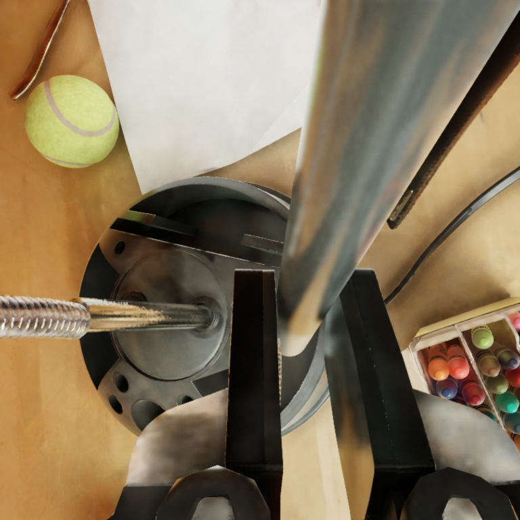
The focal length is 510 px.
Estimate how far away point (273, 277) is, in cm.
8.4
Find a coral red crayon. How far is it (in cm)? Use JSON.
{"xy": [459, 365], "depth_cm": 19.2}
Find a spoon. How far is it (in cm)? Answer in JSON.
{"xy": [30, 74], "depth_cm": 40.8}
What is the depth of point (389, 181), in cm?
3.6
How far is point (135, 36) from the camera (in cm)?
37.1
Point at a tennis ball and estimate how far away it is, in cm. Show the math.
Location: (86, 129)
Endpoints: (39, 153), (102, 90)
Size in pixels = √((102 - 39)² + (153 - 90)²) = 89 px
Actual size ≈ 6.0 cm
Distance = focal length × actual size / size in pixels = 510 × 6.0 / 89 = 34.4 cm
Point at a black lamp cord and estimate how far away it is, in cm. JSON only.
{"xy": [481, 197], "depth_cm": 29.3}
